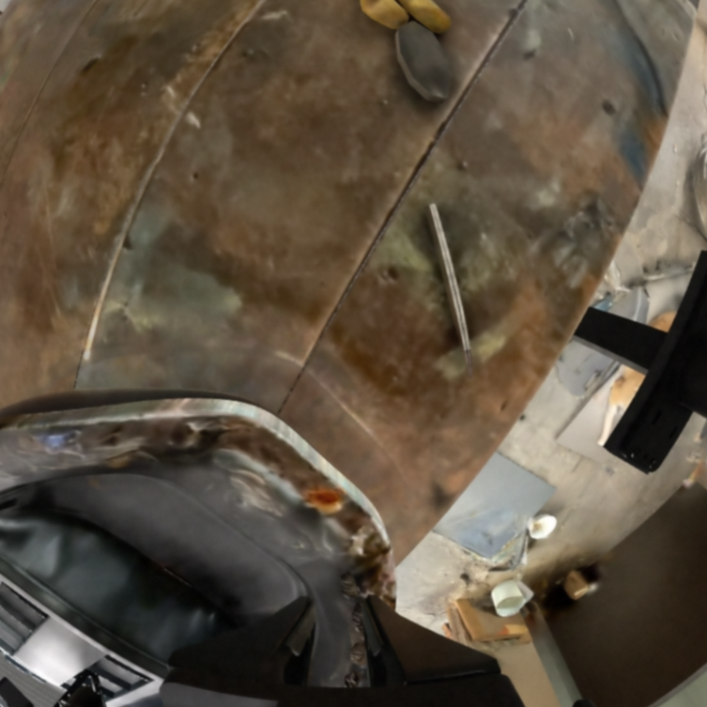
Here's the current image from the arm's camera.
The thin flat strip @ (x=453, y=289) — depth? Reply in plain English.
The thin flat strip @ (x=453, y=289) is at a depth of 8.7 in.
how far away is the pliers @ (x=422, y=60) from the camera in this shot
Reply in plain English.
From the viewpoint of this photo, the pliers @ (x=422, y=60) are 7.1 in away.
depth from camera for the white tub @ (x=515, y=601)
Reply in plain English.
The white tub @ (x=515, y=601) lies at roughly 55.3 in from the camera.
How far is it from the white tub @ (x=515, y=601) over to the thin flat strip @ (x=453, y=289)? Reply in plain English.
As the crow flies, the white tub @ (x=515, y=601) to the thin flat strip @ (x=453, y=289) is 73.2 in.
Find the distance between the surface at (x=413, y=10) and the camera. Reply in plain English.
By my estimate, the surface at (x=413, y=10) is 6.6 in from the camera.
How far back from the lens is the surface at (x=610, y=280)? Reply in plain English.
The camera is separated from the surface at (x=610, y=280) by 41.9 in.
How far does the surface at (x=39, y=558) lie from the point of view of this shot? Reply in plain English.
The surface at (x=39, y=558) sits 6.1 in from the camera.
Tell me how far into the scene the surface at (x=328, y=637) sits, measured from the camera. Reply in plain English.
The surface at (x=328, y=637) sits 7.4 in from the camera.
